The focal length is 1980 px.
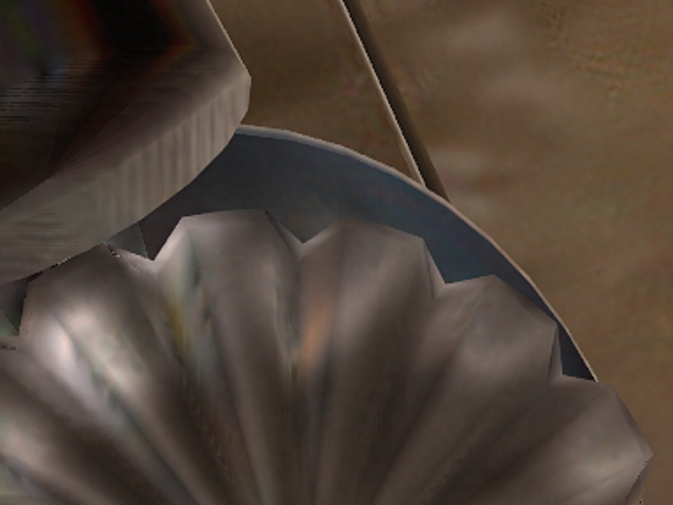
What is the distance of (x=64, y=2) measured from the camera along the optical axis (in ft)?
0.436

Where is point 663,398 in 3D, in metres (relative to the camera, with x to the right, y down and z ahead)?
(0.079, 0.035, 0.476)

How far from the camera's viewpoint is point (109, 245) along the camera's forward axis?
0.276m

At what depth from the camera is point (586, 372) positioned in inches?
12.91

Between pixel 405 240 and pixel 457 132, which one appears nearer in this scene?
pixel 405 240

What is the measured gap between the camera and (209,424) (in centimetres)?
27.5

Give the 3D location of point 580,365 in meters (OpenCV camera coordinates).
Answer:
(0.041, 0.019, 0.327)

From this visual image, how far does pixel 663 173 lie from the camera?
1.625 ft

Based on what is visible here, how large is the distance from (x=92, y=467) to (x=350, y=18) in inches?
10.40

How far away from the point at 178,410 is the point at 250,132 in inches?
1.95

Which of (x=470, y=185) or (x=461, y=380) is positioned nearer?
(x=461, y=380)

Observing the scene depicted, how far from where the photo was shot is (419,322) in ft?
0.938

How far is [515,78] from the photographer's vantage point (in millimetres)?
504

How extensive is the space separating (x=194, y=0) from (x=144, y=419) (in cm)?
13.5

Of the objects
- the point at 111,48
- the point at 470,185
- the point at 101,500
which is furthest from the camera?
the point at 470,185

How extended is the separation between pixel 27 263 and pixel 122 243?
127 millimetres

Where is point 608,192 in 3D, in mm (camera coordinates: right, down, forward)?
(68, -15, 494)

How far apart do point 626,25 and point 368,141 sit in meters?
0.074

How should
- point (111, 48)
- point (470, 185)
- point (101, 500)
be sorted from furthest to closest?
point (470, 185) > point (101, 500) > point (111, 48)

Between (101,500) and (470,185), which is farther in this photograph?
(470,185)

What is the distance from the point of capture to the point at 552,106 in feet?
1.645

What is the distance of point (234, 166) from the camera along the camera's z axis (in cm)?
29.6

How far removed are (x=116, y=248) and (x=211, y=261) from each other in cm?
1.3
